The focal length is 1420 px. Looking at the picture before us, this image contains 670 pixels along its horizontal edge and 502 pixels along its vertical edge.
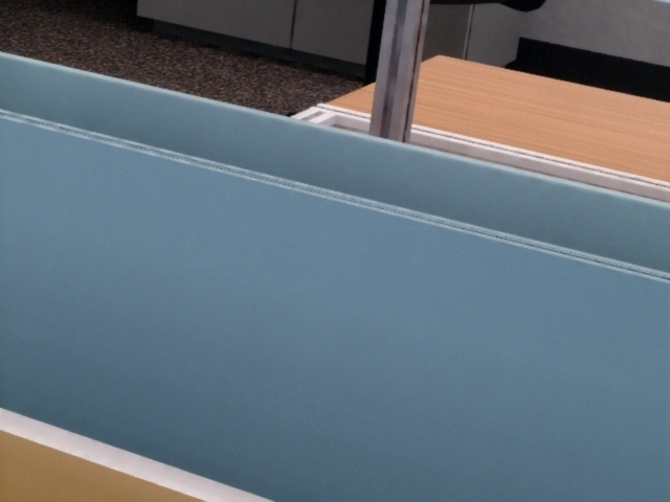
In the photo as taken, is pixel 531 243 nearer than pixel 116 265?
Yes

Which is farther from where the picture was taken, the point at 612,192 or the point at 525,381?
the point at 612,192

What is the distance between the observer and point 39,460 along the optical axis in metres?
0.322

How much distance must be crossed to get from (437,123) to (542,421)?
2.519 feet

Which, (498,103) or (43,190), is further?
(498,103)

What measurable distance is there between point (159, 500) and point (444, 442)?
6.7cm

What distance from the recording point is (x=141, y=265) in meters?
0.308

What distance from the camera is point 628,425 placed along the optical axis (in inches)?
10.67

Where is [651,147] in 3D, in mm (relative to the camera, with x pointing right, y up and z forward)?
(233, 76, 1046)

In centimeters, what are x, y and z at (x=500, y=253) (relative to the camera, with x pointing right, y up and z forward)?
(3.2, -0.1, 27.3)

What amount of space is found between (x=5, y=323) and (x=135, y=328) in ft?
0.115

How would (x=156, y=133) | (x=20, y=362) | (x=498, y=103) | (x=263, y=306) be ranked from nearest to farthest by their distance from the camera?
(x=263, y=306) → (x=20, y=362) → (x=156, y=133) → (x=498, y=103)

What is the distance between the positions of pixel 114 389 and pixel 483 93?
2.818 ft

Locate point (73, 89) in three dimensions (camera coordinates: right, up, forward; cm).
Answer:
(-6.7, 4.1, 36.4)

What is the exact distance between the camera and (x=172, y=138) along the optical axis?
1.163ft

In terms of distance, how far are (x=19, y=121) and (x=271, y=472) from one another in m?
0.094

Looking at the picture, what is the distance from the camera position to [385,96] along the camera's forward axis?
2.764ft

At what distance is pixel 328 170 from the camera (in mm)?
339

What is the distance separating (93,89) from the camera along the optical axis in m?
0.362

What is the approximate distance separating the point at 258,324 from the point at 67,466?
0.192ft

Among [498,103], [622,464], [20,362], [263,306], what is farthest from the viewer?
[498,103]

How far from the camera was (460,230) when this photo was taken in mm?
276

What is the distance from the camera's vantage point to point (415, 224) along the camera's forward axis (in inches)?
10.97
